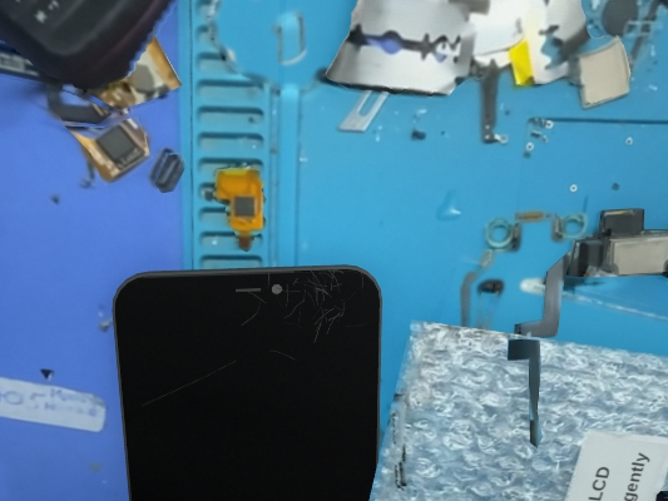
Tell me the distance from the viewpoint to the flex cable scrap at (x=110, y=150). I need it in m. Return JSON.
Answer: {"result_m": 0.159}
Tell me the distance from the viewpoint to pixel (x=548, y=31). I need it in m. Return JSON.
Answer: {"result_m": 0.163}
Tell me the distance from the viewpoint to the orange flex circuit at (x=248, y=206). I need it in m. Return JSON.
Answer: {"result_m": 0.164}
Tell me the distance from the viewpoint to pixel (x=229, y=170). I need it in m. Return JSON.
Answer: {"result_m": 0.162}
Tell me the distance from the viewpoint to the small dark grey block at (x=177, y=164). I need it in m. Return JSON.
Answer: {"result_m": 0.161}
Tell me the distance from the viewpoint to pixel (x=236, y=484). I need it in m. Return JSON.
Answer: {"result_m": 0.182}
